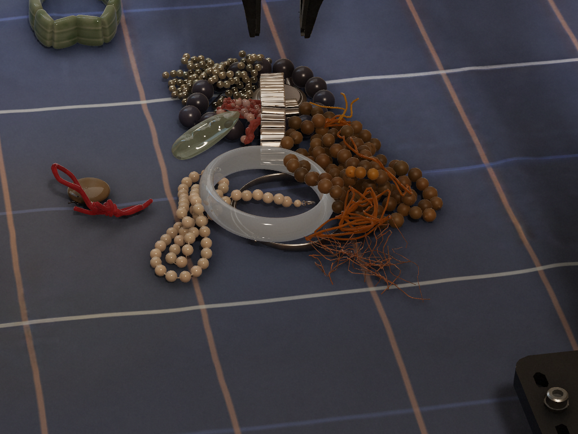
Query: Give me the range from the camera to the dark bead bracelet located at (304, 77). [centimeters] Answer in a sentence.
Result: The dark bead bracelet located at (304, 77) is at a depth of 118.9 centimetres.
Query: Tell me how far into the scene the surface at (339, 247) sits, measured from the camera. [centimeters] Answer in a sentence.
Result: Relative to the camera, the surface at (339, 247) sits at a depth of 107.2 centimetres.
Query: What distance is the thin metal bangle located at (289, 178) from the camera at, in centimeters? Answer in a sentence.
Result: From the lens, the thin metal bangle located at (289, 178) is about 112.4 centimetres away.
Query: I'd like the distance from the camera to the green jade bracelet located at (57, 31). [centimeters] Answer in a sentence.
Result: The distance between the camera and the green jade bracelet located at (57, 31) comes out to 121.1 centimetres.
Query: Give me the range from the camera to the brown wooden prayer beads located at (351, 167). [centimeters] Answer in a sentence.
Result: The distance from the camera to the brown wooden prayer beads located at (351, 167) is 108.7 centimetres.
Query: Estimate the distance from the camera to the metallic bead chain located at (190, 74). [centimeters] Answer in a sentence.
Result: From where the picture was taken, the metallic bead chain located at (190, 74) is about 119.9 centimetres away.
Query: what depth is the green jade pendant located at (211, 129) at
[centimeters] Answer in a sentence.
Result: From the viewpoint of this photo, the green jade pendant located at (211, 129) is 113.9 centimetres away.
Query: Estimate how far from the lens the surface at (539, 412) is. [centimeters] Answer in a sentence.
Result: The surface at (539, 412) is at a depth of 91.8 centimetres.
